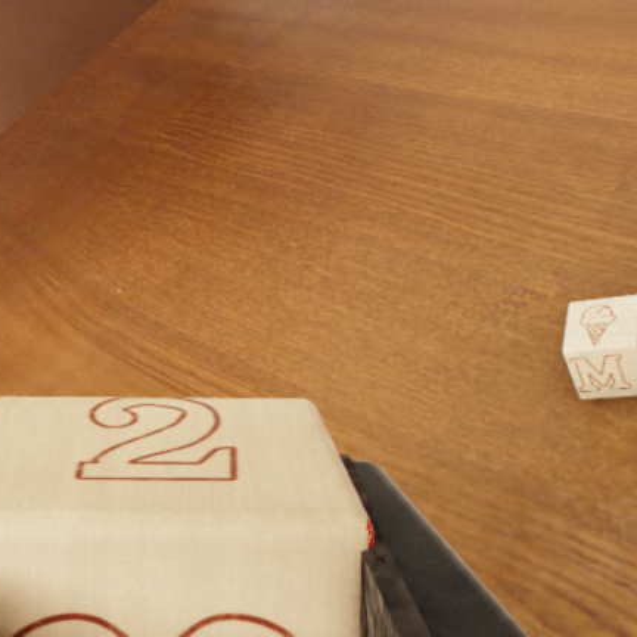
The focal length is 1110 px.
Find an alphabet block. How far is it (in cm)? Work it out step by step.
Location: (593, 353)
Endpoints: (606, 297), (613, 397)
Apparent span = √((613 - 606)² + (397 - 297)²) = 100 px
True span ≈ 4.1 cm
Depth = focal length · true span / apparent span = 1110 · 4.1 / 100 = 45.5 cm
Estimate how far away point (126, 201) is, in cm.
79.3
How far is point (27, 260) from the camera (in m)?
0.797
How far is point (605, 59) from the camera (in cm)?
64.3
